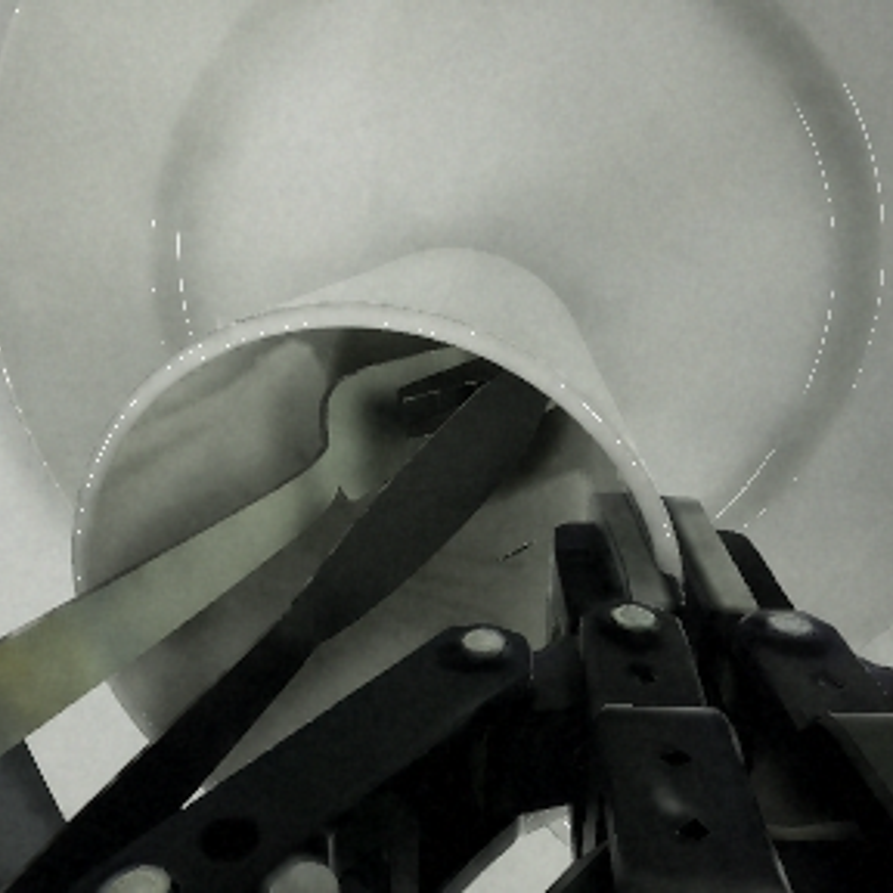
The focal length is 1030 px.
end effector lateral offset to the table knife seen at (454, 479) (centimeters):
left 2.8
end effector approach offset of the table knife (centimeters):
3.6
